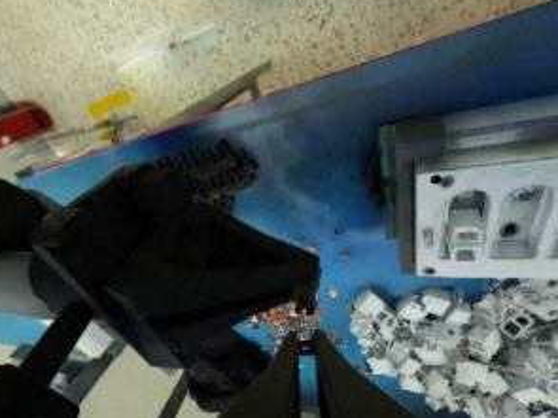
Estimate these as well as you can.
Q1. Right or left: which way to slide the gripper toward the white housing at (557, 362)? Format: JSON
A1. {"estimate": "right"}

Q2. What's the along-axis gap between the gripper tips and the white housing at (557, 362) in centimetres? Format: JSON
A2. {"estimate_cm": 10.7}

